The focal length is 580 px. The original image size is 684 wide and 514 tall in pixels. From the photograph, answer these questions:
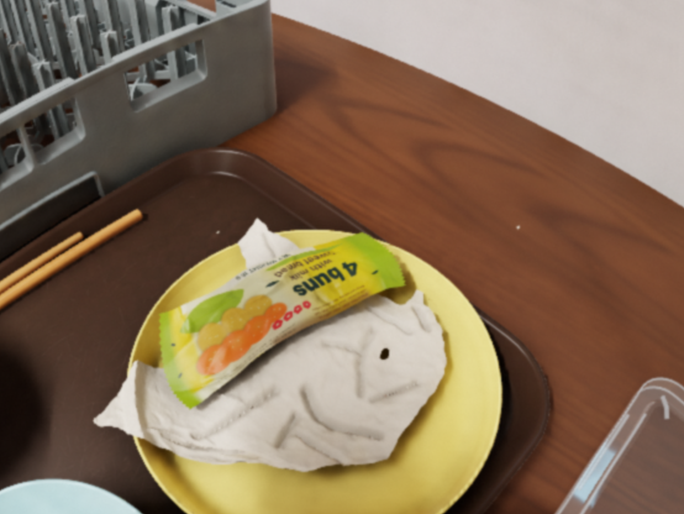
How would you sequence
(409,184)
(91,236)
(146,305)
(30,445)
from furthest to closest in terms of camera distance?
1. (409,184)
2. (91,236)
3. (146,305)
4. (30,445)

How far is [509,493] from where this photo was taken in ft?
0.857

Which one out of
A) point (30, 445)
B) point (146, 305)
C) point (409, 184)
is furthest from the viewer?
point (409, 184)

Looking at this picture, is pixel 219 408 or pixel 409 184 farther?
pixel 409 184

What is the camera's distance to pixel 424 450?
26.8 centimetres

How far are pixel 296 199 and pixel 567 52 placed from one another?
25.1 centimetres

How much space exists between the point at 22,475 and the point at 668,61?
19.49 inches

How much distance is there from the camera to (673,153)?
409mm

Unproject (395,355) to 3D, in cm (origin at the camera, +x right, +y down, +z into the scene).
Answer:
(2.8, 5.0, 29.3)

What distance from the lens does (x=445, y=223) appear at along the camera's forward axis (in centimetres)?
38.8

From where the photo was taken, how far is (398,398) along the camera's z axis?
0.902ft

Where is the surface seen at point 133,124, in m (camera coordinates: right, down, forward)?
(-0.137, -0.091, 0.363)

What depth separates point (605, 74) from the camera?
41.4 centimetres

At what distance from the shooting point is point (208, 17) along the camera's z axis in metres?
0.460

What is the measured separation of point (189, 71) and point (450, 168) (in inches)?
9.89

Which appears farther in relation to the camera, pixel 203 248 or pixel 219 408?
pixel 203 248

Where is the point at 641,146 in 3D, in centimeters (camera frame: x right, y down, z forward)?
(24.2, -9.6, 42.7)

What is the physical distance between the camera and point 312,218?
1.212 ft

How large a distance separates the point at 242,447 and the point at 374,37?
0.427 m

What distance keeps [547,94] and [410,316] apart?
267 mm

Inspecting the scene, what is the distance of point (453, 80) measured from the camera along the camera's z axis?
0.516 metres

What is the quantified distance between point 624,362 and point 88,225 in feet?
1.147

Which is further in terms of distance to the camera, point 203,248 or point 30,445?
point 203,248
